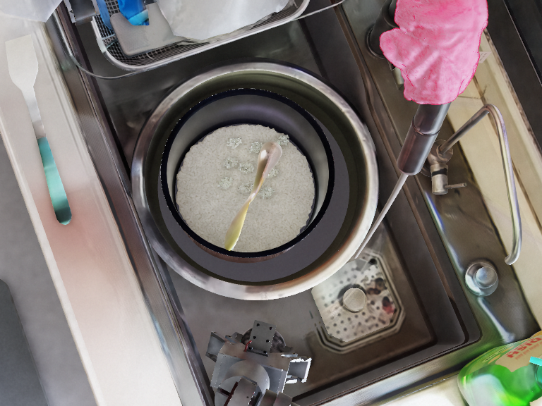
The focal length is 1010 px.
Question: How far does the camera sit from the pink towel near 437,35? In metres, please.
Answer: 0.9 meters.

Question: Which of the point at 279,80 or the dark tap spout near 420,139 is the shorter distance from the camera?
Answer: The dark tap spout near 420,139.

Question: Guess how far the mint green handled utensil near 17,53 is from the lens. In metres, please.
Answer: 1.3 meters.

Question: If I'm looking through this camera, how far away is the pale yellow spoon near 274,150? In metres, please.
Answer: 1.5 meters.

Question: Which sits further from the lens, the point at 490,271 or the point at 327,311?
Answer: The point at 327,311.

